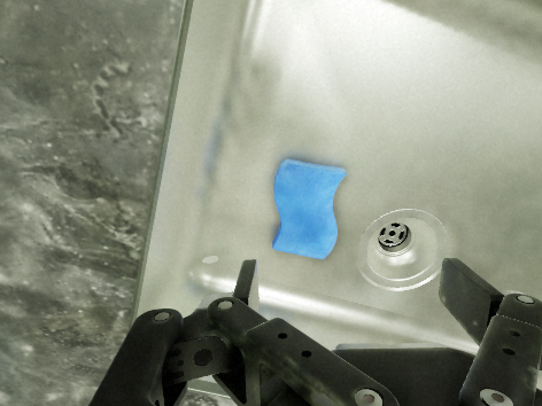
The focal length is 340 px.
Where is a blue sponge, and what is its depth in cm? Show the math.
Pixel: (318, 237)
Opposite edges: (275, 204), (334, 213)
Span in the image = sqrt((334 - 275)^2 + (213 - 204)^2) = 60 px
True span: about 6.6 cm
Depth = focal length * true span / span in the image = 340 * 6.6 / 60 = 37.4 cm
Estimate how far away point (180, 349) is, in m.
0.103
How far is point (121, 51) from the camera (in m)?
0.195
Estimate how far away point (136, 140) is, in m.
0.215
